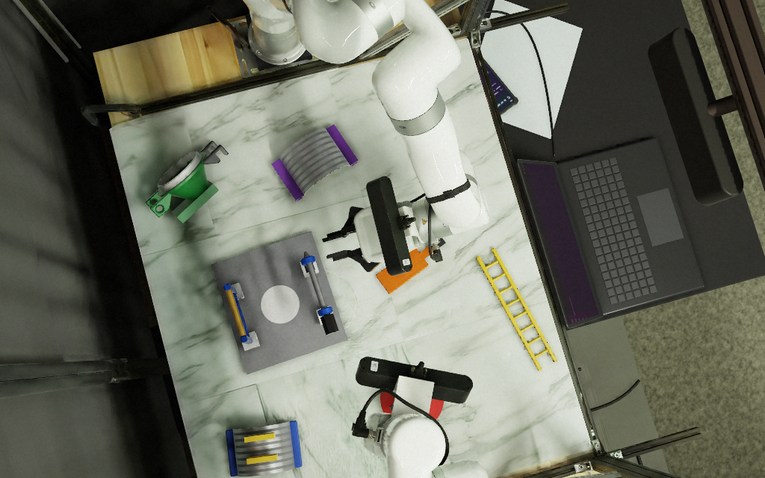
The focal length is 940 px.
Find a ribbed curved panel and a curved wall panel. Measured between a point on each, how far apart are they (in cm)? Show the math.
Ribbed curved panel: at (320, 159), depth: about 185.5 cm
Curved wall panel: at (261, 441), depth: about 178.8 cm
Offset across the image: about 55.1 cm
Depth offset = 185.5 - 178.8 = 6.7 cm
Distance = sqrt(offset across the image^2 + depth offset^2) = sqrt(55.1^2 + 6.7^2) = 55.5 cm
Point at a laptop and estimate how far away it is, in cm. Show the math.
Position in the image: (586, 207)
Edge pixels: (588, 154), (635, 307)
Span in pixels = sqrt((635 - 588)^2 + (307 - 154)^2) = 160 px
Actual span: about 36.2 cm
Distance = focal length * actual span / span in pixels = 940 * 36.2 / 160 = 212.7 cm
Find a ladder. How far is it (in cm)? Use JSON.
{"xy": [542, 337], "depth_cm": 189.2}
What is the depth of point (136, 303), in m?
2.50
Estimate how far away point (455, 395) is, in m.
1.40
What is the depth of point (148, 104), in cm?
190.4
